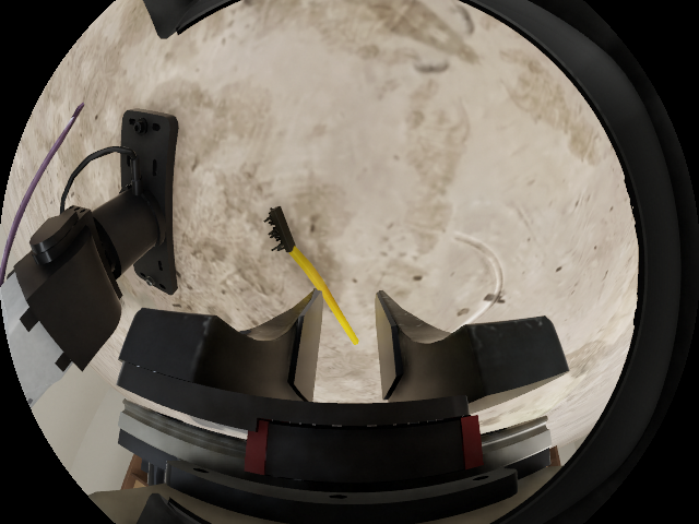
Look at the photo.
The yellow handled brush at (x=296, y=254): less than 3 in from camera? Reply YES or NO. NO
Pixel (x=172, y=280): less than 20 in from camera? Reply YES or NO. YES
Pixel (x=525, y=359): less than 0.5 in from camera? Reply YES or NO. NO
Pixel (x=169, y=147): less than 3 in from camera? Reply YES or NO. NO
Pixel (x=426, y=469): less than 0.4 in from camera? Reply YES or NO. NO
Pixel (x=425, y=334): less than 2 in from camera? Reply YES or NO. NO
